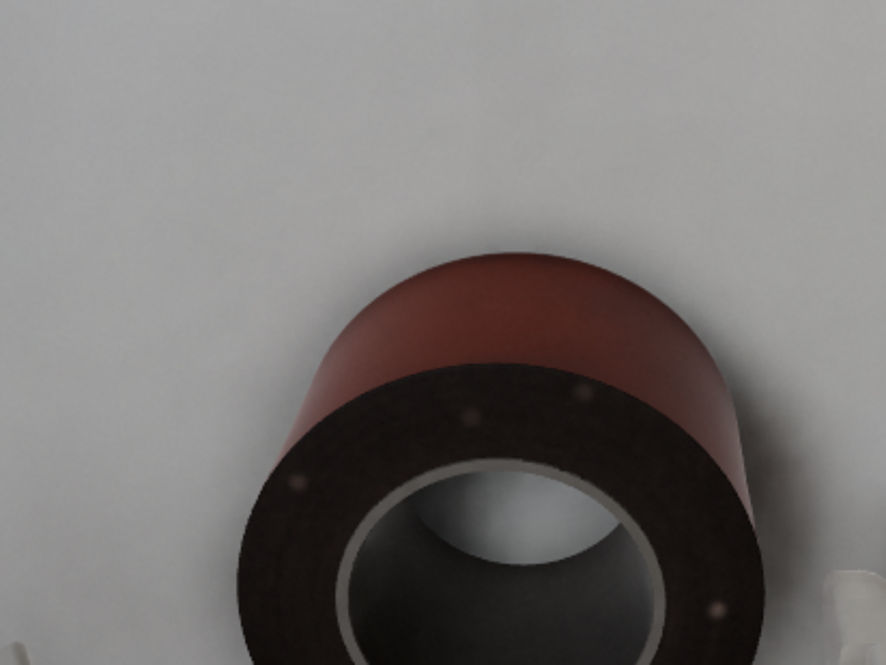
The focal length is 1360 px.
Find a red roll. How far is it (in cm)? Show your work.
Location: (644, 399)
Edges: (252, 511), (752, 511)
Span in the image = 752 - 252 = 500 px
Real span ≈ 4.1 cm
Distance from the camera = focal length * real span / span in the image = 1360 * 4.1 / 500 = 11.2 cm
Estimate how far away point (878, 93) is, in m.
0.128
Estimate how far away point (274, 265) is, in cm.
13.3
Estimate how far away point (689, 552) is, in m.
0.113
